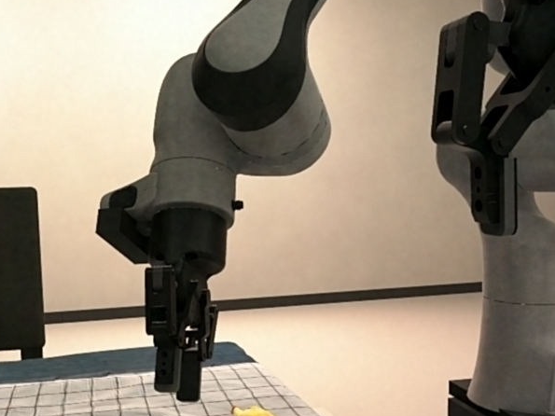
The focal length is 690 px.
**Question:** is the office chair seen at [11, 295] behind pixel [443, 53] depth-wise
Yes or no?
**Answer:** yes

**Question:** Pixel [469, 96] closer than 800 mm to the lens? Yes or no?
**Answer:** yes

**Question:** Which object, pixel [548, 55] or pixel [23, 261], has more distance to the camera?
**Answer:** pixel [23, 261]

